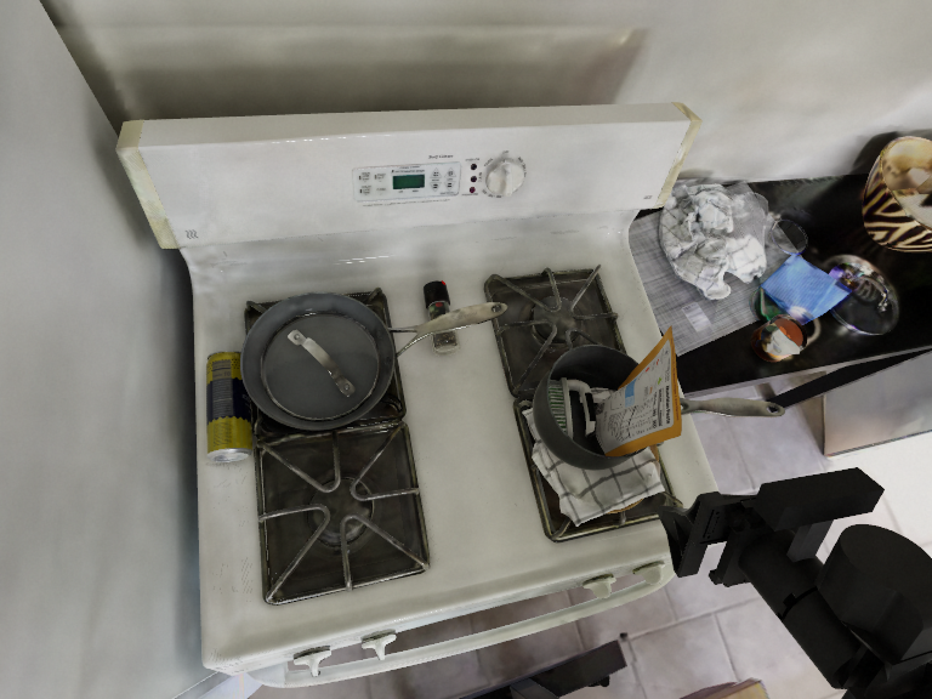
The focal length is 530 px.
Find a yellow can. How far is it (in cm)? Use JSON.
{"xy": [233, 428], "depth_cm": 71.1}
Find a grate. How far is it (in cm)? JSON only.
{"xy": [284, 600], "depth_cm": 68.8}
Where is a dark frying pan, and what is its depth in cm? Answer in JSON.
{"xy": [453, 318], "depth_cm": 76.1}
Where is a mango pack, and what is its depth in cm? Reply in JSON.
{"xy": [618, 422], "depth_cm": 71.4}
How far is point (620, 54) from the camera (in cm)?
89.8
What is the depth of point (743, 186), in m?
1.350
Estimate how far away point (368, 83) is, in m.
0.838
